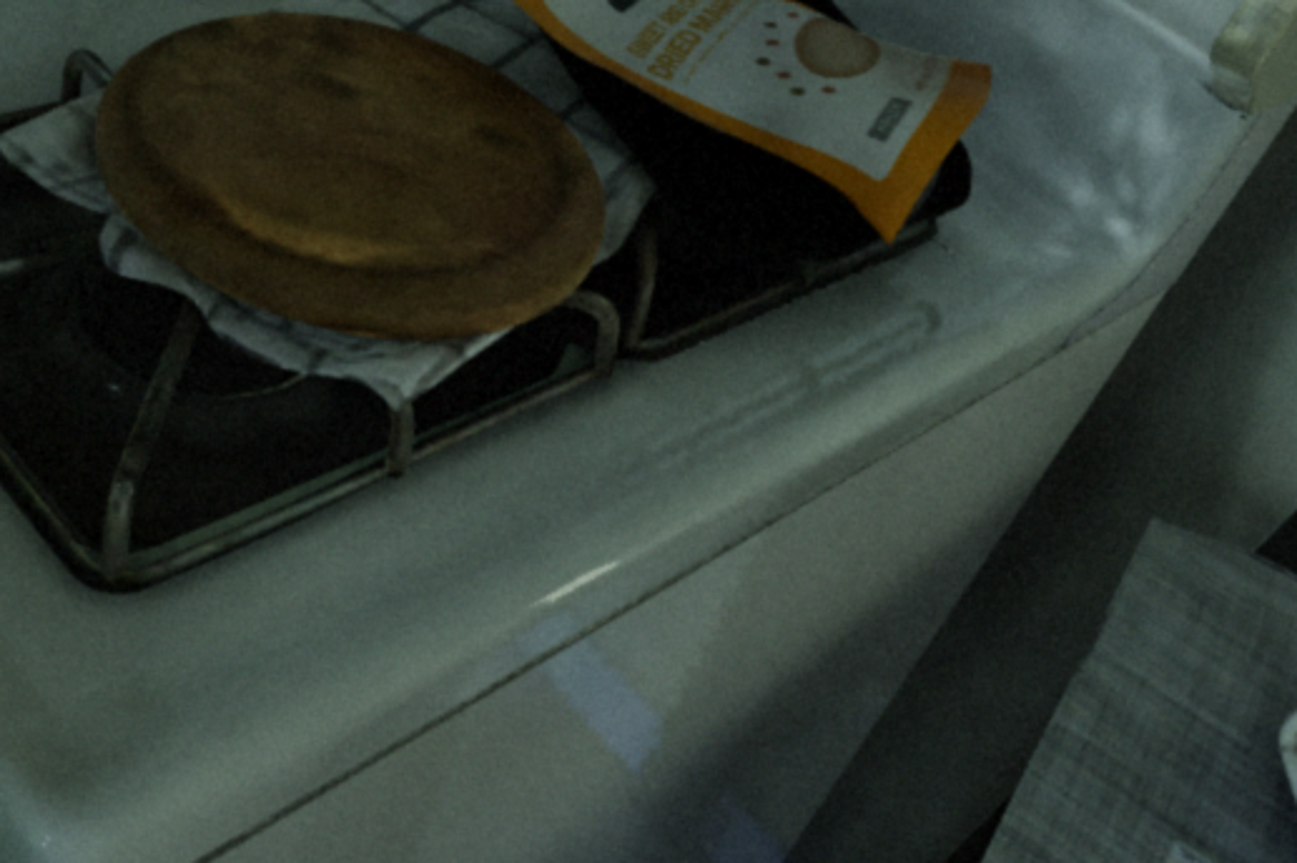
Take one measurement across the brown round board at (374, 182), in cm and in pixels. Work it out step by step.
Real size ≈ 17.9 cm
Endpoints: (97, 103), (599, 247)
Apparent size = sqrt((599 - 97)^2 + (247 - 103)^2) = 522 px
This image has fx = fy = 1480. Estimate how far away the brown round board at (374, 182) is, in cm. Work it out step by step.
Depth = focal length * real size / apparent size = 1480 * 17.9 / 522 = 50.8 cm
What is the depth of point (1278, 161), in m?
0.879
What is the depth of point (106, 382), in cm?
51.0
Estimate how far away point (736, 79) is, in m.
0.608
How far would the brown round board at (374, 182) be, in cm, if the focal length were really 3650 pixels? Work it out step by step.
Depth = focal length * real size / apparent size = 3650 * 17.9 / 522 = 125.2 cm
